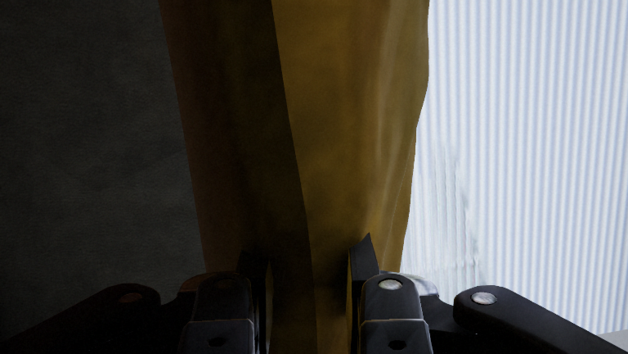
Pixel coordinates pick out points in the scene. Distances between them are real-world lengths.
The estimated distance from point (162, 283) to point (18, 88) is 10.9 in.
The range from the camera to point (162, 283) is 30.6 in.
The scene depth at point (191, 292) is 5.7 in.
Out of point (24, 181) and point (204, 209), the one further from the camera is point (24, 181).
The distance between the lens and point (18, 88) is 24.8 in.
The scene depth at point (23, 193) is 26.5 in.
